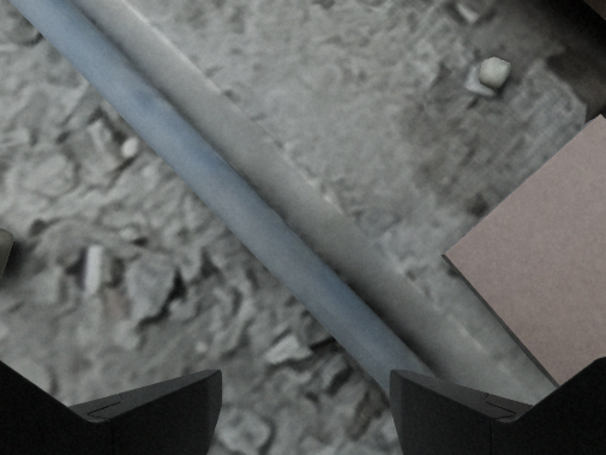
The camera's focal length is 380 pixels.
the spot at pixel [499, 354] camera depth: 15.8 centimetres.
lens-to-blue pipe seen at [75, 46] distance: 15.8 centimetres.
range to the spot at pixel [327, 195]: 16.3 centimetres.
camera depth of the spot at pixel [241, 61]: 17.5 centimetres.
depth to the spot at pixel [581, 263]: 15.8 centimetres.
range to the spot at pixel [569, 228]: 16.0 centimetres.
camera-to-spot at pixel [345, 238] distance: 16.2 centimetres.
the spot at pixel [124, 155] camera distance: 17.1 centimetres.
